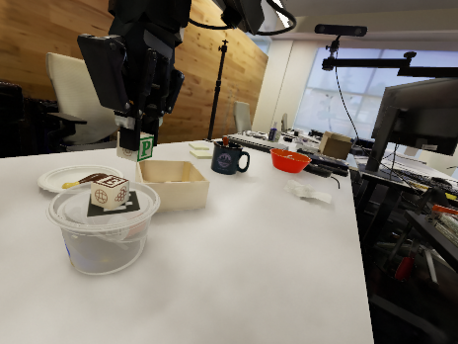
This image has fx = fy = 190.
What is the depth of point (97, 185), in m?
0.221
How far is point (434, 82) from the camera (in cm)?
92.4
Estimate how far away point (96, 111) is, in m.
1.416
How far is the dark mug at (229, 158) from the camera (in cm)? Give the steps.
Real size ≈ 12.6 cm
Edges: (212, 156), (249, 161)
Size in pixels = √((249 − 212)² + (161 − 156)²) = 37 px
Depth = focal length × real size ÷ size in pixels = 190 × 12.6 ÷ 37 = 64.7 cm
